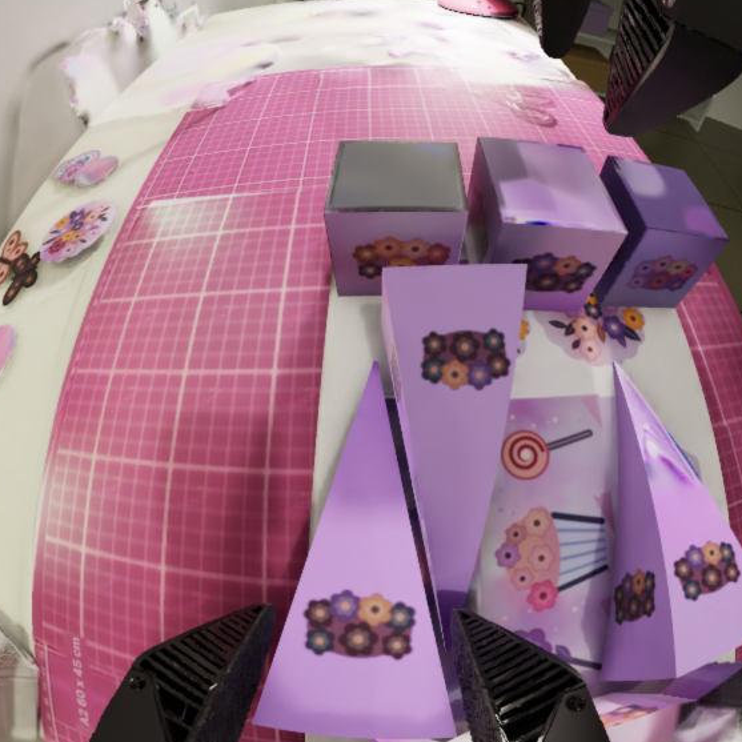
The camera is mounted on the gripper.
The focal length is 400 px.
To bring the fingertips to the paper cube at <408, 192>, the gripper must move 1.8cm to the right, 15.2cm up and 6.2cm forward.
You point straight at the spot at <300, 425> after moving 3.1cm to the left and 4.8cm up.
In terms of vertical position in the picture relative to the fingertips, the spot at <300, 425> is further up.
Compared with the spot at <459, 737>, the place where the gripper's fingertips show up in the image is higher.
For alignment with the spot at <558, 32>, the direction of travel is right.
